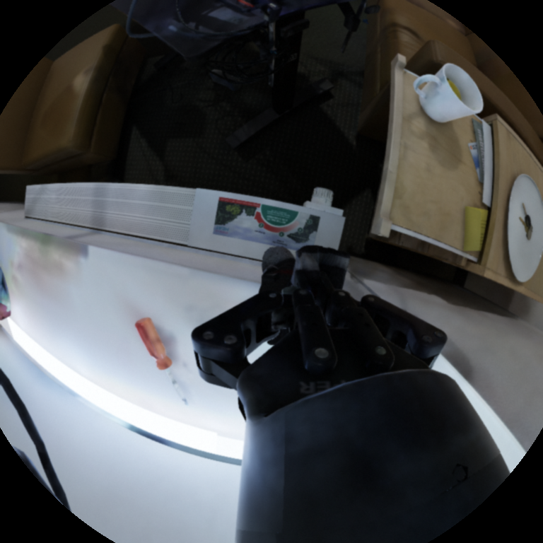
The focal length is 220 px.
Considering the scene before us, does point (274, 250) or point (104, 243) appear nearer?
point (274, 250)

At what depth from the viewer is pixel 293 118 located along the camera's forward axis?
0.864m

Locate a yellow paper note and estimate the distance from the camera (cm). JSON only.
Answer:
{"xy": [471, 234], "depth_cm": 28.9}

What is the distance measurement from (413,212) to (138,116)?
140.7cm

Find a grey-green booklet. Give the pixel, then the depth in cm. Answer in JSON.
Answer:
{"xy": [480, 157], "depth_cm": 25.7}

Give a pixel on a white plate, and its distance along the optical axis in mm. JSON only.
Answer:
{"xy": [513, 238], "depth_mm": 256}

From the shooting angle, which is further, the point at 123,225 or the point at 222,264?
the point at 123,225

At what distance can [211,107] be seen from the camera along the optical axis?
854 millimetres

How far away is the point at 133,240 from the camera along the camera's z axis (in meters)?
0.423

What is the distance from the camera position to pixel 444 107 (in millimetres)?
198

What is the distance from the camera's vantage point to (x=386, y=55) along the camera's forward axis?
428 millimetres

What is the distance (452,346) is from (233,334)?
28.8 cm

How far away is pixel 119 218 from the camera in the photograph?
41.0 centimetres

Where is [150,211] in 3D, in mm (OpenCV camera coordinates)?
(-261, -129, 405)

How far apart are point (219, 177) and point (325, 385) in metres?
1.047

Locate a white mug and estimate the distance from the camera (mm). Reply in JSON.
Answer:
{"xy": [449, 109], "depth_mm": 195}

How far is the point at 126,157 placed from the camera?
91.9cm

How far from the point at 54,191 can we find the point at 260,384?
79.2 centimetres

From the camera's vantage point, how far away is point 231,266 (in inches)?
15.35

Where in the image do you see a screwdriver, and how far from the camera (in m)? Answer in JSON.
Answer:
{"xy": [159, 350], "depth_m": 0.287}

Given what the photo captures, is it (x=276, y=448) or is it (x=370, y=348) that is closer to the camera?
(x=276, y=448)

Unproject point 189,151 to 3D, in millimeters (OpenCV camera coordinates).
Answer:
(-415, -604, 917)
